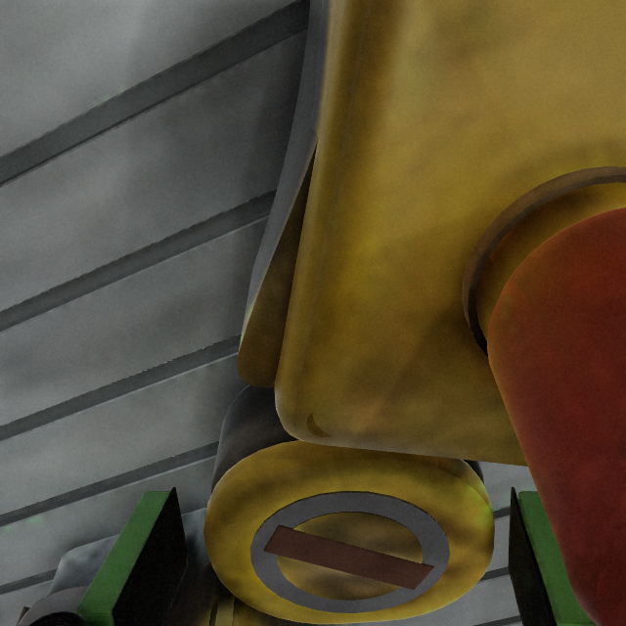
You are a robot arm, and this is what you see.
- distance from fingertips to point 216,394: 4 centimeters
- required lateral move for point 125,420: left
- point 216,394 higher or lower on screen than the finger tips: higher
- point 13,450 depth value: 18 centimeters
